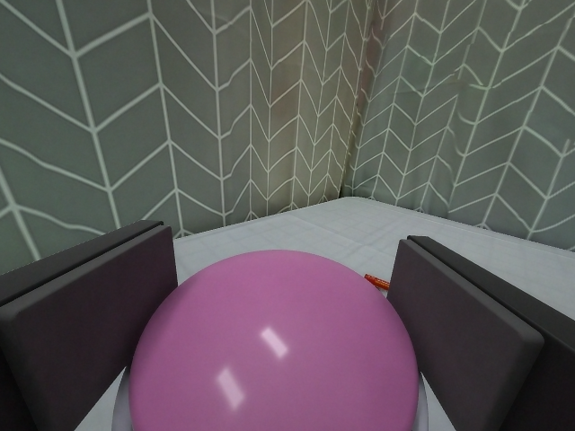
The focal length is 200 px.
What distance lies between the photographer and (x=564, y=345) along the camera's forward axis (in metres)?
0.025

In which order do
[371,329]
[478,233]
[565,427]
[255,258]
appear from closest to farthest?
[565,427], [371,329], [255,258], [478,233]

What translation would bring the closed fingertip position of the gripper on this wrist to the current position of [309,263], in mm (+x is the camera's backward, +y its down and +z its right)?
(-6, 0, 9)

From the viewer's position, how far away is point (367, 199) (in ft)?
2.060

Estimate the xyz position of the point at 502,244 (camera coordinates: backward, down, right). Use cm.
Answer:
(-36.6, 5.9, 41.7)

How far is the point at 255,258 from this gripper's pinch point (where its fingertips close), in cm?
1.5

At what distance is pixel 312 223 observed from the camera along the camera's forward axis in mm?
422

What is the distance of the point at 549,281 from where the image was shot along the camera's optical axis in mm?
261

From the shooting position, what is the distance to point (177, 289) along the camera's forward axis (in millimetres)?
65

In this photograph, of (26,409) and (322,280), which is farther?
(322,280)

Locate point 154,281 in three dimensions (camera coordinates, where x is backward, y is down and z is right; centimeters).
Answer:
(-5.7, 1.8, -3.6)

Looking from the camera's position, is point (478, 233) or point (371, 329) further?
point (478, 233)

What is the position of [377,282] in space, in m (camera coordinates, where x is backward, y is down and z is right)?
(-0.235, 0.082, 0.109)

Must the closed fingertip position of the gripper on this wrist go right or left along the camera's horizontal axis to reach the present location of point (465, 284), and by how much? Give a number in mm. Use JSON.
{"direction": "right", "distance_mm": 36}

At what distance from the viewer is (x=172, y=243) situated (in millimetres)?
64

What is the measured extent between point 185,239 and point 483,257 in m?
0.490

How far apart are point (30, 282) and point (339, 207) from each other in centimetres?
53.1

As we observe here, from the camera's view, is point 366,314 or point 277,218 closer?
point 366,314

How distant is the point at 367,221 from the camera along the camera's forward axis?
0.448m

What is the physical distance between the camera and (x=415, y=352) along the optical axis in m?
0.050

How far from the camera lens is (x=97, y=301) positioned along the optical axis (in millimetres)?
41

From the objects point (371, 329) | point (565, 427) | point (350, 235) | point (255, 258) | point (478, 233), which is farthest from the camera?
point (478, 233)

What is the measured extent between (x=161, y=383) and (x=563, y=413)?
0.062m

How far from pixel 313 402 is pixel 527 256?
0.508m

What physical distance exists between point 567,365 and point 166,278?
8.2 centimetres

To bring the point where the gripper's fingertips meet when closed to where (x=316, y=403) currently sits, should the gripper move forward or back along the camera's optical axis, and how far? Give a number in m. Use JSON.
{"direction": "back", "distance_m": 0.031}
